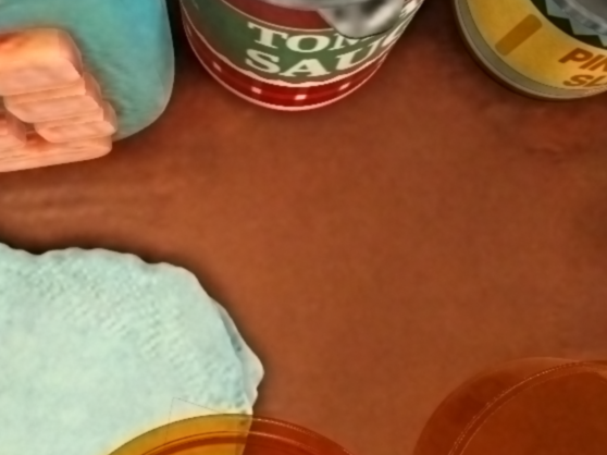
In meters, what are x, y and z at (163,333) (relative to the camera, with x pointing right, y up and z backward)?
(-0.041, -0.031, -0.215)

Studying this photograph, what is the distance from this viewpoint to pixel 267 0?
0.486 ft

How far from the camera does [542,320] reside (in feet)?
0.772

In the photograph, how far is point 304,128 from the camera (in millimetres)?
233

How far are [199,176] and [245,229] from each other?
0.83 inches

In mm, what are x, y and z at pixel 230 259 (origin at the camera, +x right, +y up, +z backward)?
(-23, -10, -227)

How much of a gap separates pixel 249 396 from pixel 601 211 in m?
0.122

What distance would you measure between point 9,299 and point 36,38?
114 mm

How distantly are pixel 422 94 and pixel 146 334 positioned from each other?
112mm

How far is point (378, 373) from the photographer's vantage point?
22.9cm

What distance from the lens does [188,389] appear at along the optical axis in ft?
0.704

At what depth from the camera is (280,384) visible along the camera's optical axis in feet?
0.741

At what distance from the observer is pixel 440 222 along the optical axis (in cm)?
23.5

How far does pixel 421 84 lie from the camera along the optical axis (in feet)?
0.779

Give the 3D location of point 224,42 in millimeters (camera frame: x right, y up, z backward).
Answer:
(-20, 46, -188)

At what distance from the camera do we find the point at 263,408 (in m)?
0.225
